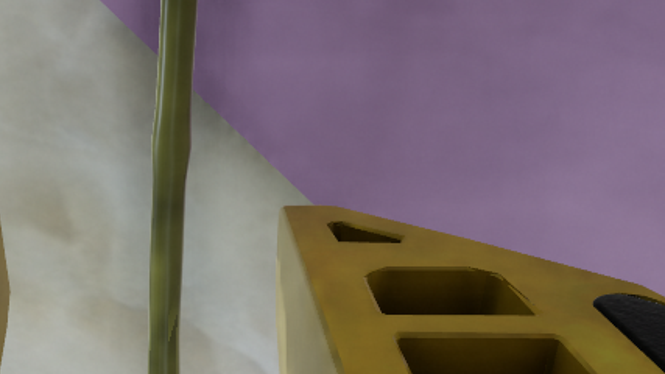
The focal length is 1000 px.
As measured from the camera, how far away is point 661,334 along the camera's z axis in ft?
0.220

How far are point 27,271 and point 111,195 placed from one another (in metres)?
0.021

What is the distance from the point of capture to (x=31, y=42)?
0.129 meters

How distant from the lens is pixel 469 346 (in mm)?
67

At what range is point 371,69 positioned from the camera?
0.127m

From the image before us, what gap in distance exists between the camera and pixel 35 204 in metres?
0.145

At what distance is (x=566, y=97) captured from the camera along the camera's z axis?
13.0 cm

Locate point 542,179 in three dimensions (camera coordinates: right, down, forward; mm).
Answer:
(28, -1, 138)

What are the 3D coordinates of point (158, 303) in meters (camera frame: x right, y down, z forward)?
(-0.021, 0.014, 0.119)

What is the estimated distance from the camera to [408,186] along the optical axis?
0.456 ft

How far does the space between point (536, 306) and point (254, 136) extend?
0.224ft

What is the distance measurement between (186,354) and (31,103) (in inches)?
2.03

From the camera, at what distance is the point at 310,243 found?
0.084 m

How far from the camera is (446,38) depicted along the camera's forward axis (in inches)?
4.90

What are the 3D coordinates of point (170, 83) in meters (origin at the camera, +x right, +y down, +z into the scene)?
(-0.017, -0.011, 0.105)
